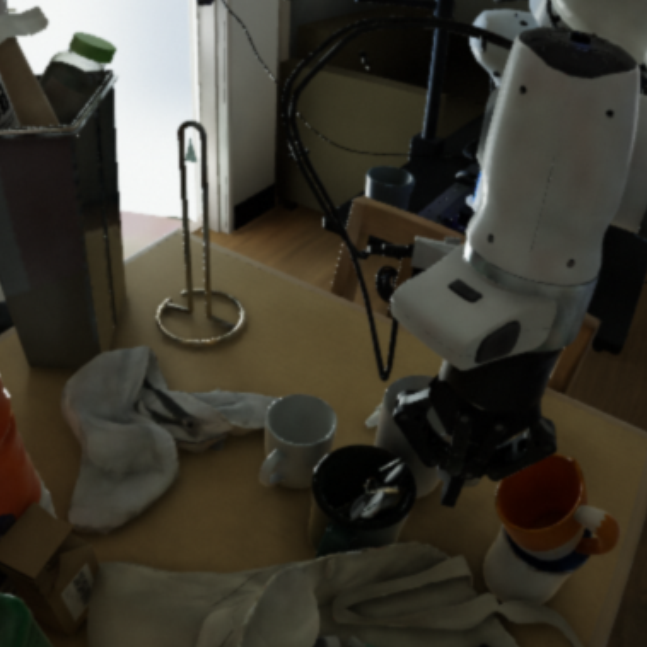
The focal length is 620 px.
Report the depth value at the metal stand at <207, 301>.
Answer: about 87.1 cm
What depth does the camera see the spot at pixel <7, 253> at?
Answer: about 65.9 cm
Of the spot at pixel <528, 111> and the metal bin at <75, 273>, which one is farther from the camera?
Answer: the metal bin at <75, 273>
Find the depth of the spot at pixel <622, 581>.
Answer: about 60.3 cm
